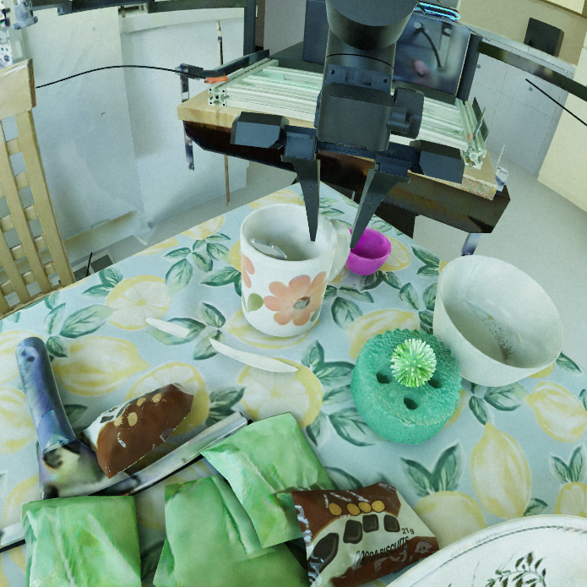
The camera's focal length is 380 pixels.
Operator: Is the spot at pixel (x=49, y=323) nearer the camera than the green pack at pixel (x=85, y=558), or is it the reverse?
Robot: The green pack at pixel (x=85, y=558)
Operator: Okay, the brown snack packet at pixel (x=353, y=540) versus the small white bowl at pixel (x=482, y=309): which one's closer to the camera?
Robot: The brown snack packet
Operator: Q: distance between the green spiky ball at pixel (x=414, y=360) and the green pack at pixel (x=85, y=558)?
Robot: 26.8 centimetres
Operator: How far does the spot at pixel (x=156, y=441) lie from the point of view of this shot?
Robot: 24.9 centimetres
Operator: Depth of the green spiky ball at pixel (x=414, y=360) from the viewer?
Robot: 27.5 centimetres
Operator: Checking: how far is the spot at pixel (x=295, y=447) from my camera right now?
Robot: 28.0 centimetres
Operator: Which of the spot at pixel (x=391, y=33) and the spot at pixel (x=422, y=52) is at the front, depth-wise?
Robot: The spot at pixel (x=391, y=33)
Operator: Looking at this photo, what's the depth of the spot at pixel (x=505, y=502)?
Robot: 26.5 centimetres
